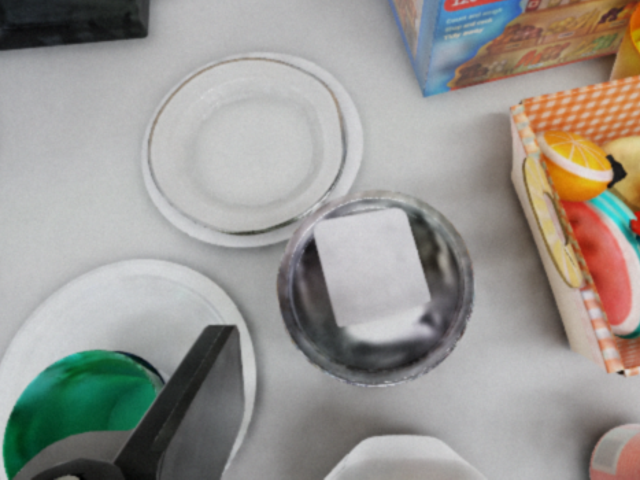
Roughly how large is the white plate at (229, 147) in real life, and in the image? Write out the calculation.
Physical size ≈ 15.7 cm
Edge pixels: (148, 146), (345, 146)
Size in pixels = 345 − 148 = 197 px
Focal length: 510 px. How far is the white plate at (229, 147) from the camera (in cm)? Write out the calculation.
Distance = focal length × physical size / size in pixels = 510 × 15.7 / 197 = 40.6 cm
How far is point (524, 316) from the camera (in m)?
0.38
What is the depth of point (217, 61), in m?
0.44
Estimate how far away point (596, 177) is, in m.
0.33
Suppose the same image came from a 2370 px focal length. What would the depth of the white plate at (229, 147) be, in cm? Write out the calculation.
Distance = focal length × physical size / size in pixels = 2370 × 15.7 / 197 = 188.9 cm
